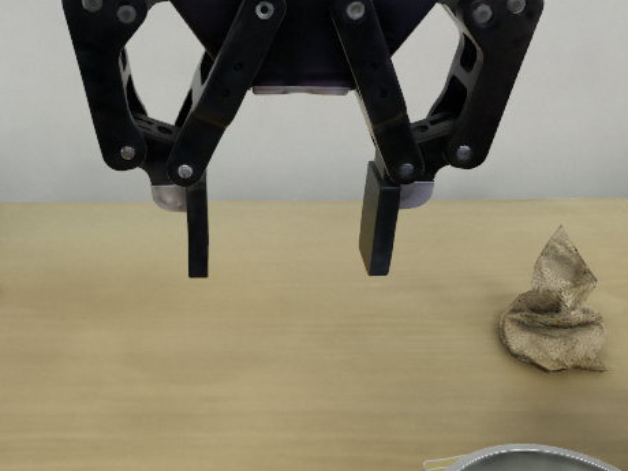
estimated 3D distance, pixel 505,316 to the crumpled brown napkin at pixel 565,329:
1.7 in.
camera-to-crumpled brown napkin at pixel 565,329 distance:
23.0 in.
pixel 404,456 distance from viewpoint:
19.2 in.
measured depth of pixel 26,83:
30.6 in.
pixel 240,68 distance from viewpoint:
8.7 in.
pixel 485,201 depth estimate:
30.8 in.
